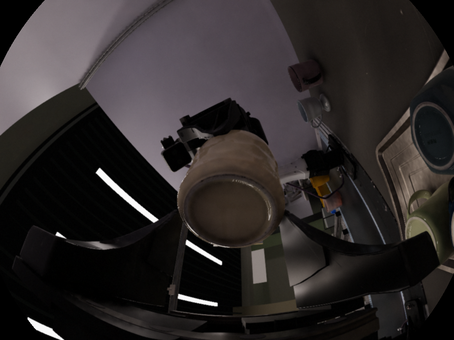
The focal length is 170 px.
Q1. will need to grip the cream mug at (239,195), how wide is it
[metres] Just the number.
A1. 0.075

Q2. For the cream mug at (239,195) and the purple mug at (303,75), which is farther from the camera?
A2. purple mug

